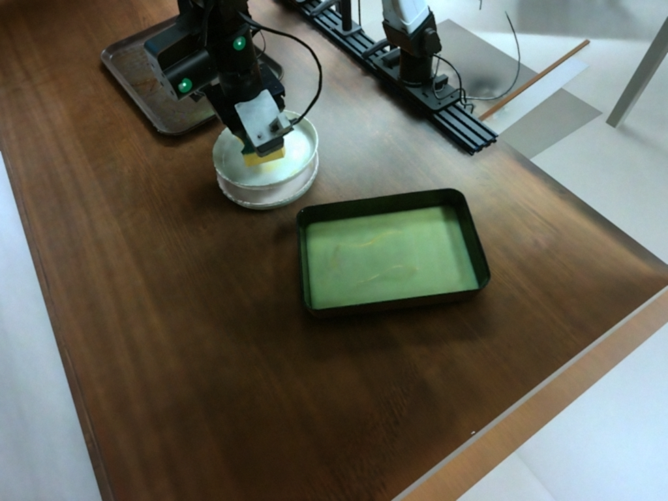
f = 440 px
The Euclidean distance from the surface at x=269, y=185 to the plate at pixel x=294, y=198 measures 5.9cm.
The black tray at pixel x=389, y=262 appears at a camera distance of 67.9cm.
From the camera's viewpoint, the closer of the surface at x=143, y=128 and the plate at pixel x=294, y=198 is the plate at pixel x=294, y=198.
